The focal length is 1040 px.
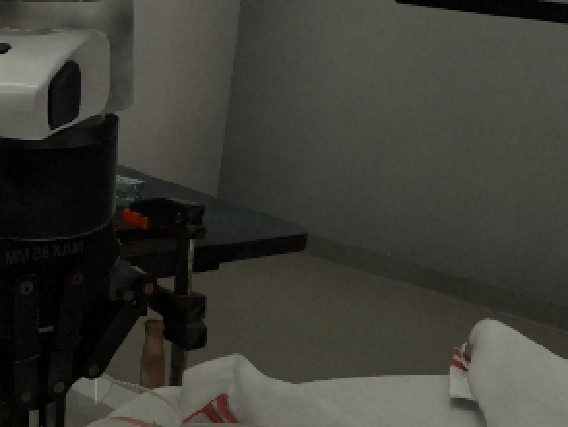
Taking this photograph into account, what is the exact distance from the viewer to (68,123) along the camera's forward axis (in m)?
0.398

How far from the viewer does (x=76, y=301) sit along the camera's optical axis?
475 millimetres

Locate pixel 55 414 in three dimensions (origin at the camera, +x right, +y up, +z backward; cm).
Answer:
(-11.0, -9.6, -49.0)

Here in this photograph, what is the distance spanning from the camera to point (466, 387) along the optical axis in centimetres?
85.2

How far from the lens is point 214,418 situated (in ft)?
2.245

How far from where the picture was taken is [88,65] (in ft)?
1.336

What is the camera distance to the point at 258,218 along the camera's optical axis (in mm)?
1095

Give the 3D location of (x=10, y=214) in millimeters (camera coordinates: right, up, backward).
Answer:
(-114, 0, -428)

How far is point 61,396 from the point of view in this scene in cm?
49.0

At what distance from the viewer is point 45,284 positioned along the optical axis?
1.533 ft

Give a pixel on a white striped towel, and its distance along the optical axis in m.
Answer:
(543,418), 0.796 m
